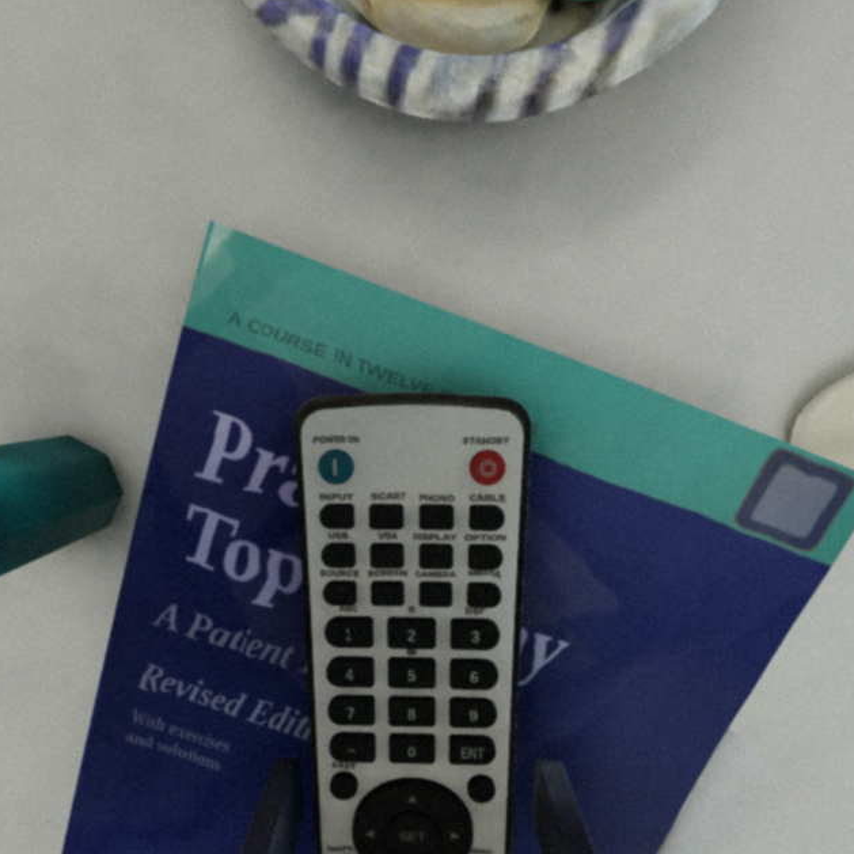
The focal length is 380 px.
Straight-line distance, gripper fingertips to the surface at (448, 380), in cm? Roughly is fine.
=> 11 centimetres
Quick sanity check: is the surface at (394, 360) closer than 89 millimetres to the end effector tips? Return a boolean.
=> False
